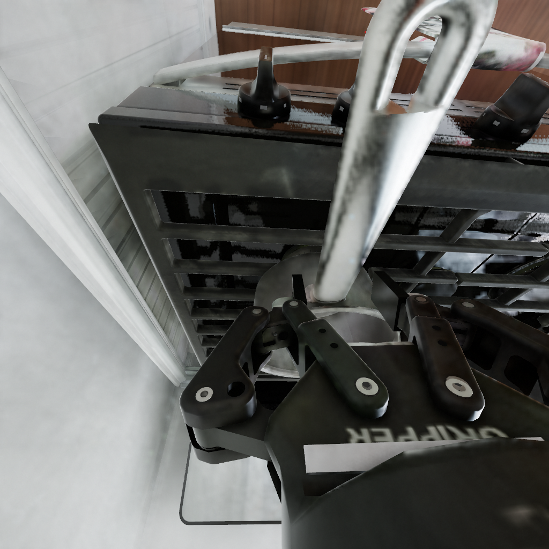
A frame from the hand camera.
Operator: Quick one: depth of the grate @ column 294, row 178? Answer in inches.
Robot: The depth is 6.9 inches.
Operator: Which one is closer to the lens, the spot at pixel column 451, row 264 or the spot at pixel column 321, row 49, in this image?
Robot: That's the spot at pixel column 321, row 49.
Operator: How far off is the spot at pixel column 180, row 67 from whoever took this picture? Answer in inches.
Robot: The camera is 10.3 inches from the spot at pixel column 180, row 67.
